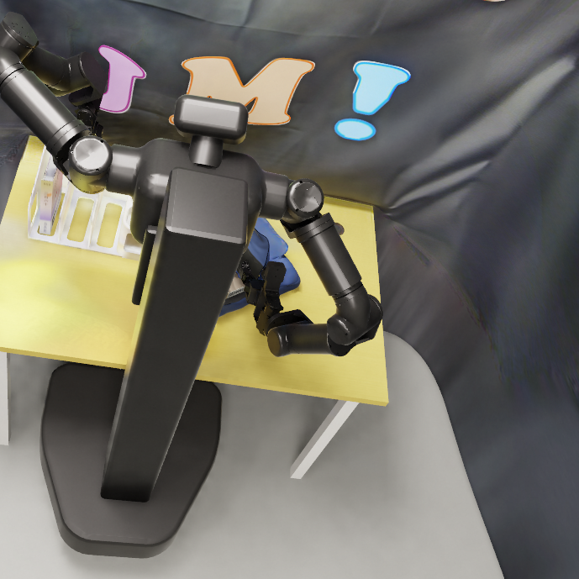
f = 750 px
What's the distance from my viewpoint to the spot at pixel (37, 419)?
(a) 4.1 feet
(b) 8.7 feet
b
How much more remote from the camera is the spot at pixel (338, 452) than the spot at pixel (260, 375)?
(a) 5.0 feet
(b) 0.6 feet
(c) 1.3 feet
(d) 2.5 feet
d
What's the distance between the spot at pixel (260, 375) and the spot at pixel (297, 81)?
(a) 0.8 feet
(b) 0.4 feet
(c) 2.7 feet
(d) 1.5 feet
c
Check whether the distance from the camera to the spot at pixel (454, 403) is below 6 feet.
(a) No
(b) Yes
a
